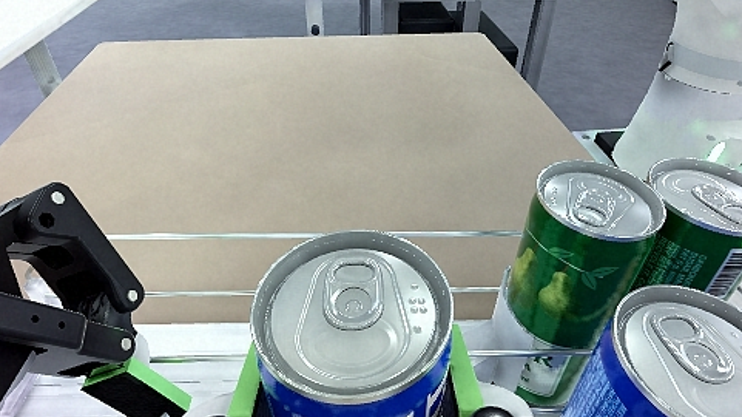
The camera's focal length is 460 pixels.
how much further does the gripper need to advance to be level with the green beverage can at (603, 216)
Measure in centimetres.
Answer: 4.0 centimetres.
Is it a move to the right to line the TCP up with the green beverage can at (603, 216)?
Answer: Yep.
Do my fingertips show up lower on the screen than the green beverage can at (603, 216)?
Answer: Yep.
